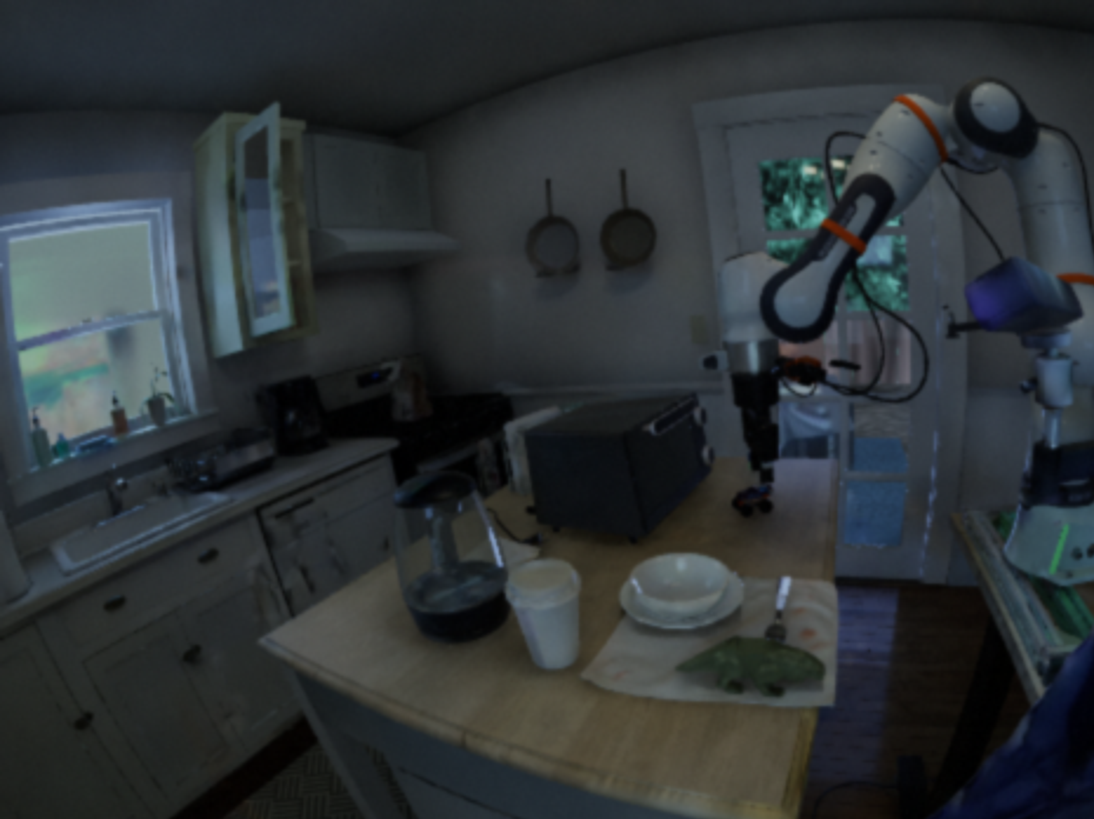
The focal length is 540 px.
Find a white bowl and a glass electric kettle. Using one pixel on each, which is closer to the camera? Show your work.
White bowl: pixel (706, 580), depth ≈ 74.2 cm
Glass electric kettle: pixel (441, 551), depth ≈ 64.3 cm
Depths: 64.3 < 74.2
Answer: glass electric kettle
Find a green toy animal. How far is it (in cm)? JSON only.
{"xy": [770, 655], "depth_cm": 50.9}
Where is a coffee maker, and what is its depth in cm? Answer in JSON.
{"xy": [285, 391], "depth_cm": 191.4}
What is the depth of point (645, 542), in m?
0.935
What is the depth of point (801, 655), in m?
0.507
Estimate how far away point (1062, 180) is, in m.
0.456
